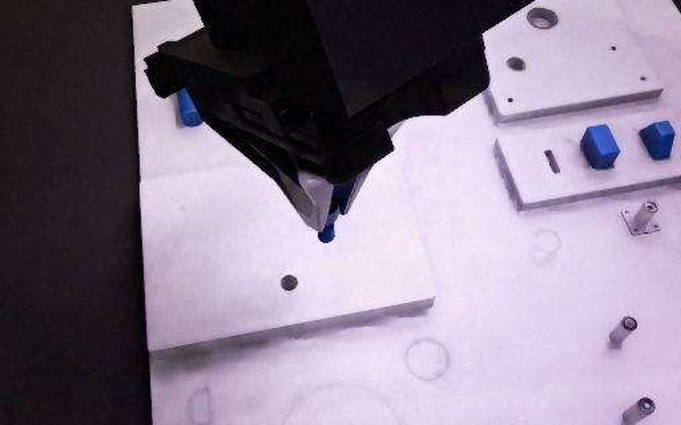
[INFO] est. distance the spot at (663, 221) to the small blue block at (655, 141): 0.048 m
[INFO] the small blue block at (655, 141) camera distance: 0.391 m
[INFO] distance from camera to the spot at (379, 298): 0.345 m
